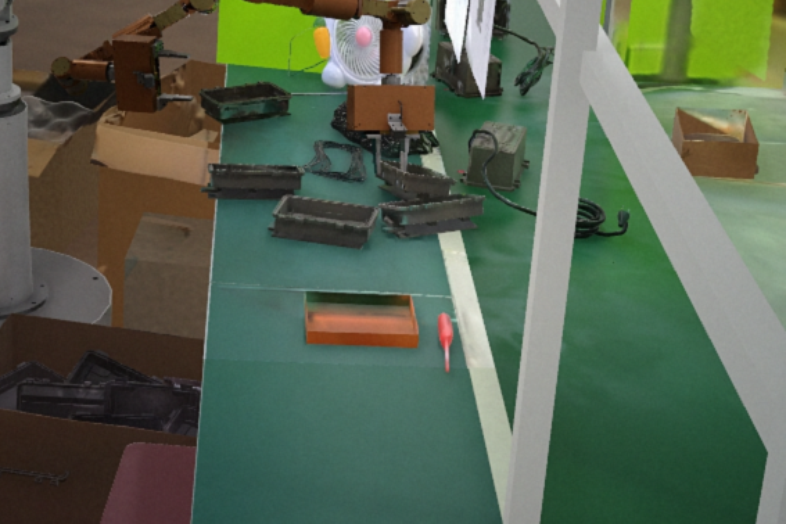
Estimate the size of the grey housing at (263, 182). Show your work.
Actual size ≈ 16.7 cm
Edges: (209, 181), (300, 183)
Size in the image = √((300 - 209)² + (183 - 181)²) = 91 px
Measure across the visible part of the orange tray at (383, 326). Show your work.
Actual size ≈ 17.8 cm
Edges: (305, 317), (417, 321)
Size in the image = √((417 - 305)² + (321 - 317)²) = 112 px
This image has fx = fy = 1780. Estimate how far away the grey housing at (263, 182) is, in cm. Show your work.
Distance = focal length · actual size / size in the image = 1780 · 16.7 / 91 = 326.7 cm
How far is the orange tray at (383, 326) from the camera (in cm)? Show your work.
Distance = focal length · actual size / size in the image = 1780 · 17.8 / 112 = 282.9 cm
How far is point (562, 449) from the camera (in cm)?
249.1
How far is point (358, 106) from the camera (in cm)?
322.8
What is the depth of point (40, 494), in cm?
308.5
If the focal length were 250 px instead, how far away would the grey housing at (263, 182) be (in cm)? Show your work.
Distance = focal length · actual size / size in the image = 250 · 16.7 / 91 = 45.9 cm
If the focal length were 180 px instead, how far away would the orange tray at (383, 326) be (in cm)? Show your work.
Distance = focal length · actual size / size in the image = 180 · 17.8 / 112 = 28.6 cm
